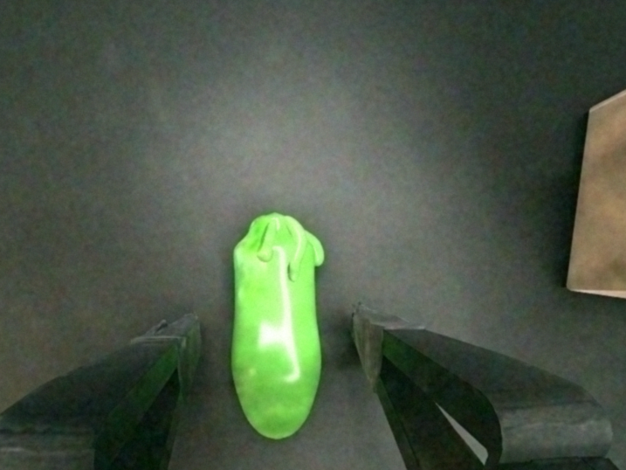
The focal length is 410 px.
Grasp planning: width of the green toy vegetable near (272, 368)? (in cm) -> ~2.8 cm
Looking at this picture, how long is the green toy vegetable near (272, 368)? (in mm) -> ~75 mm
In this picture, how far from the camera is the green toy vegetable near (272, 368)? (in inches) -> ~5.1 in
